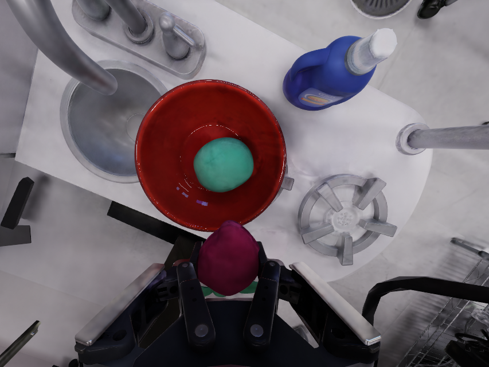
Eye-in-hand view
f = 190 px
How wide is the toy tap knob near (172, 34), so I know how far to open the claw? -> 2.5 centimetres.
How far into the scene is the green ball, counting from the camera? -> 18.7 centimetres.
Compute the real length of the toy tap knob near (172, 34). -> 4.4 centimetres.
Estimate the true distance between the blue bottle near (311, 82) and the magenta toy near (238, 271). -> 19.1 centimetres.
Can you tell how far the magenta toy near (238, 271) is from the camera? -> 14.8 centimetres.
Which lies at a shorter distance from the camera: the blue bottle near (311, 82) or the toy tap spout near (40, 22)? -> The toy tap spout.
